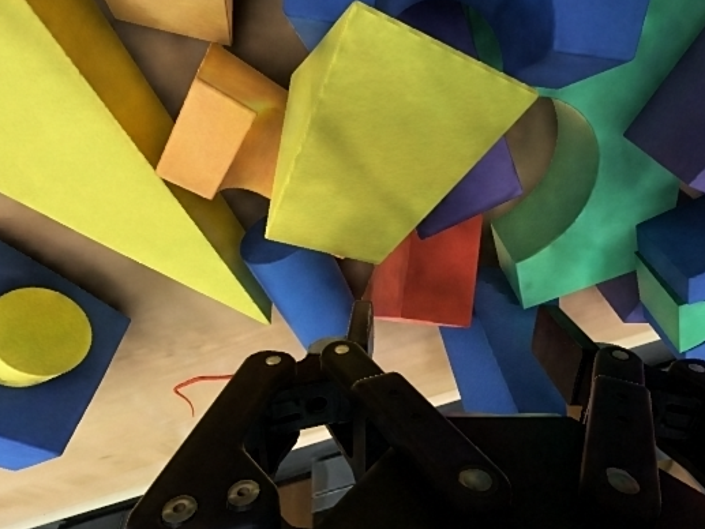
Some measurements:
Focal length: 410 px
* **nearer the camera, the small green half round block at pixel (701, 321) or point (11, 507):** The small green half round block at pixel (701, 321).
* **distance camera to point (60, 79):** 0.130 m.
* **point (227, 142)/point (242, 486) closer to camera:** Point (242, 486).
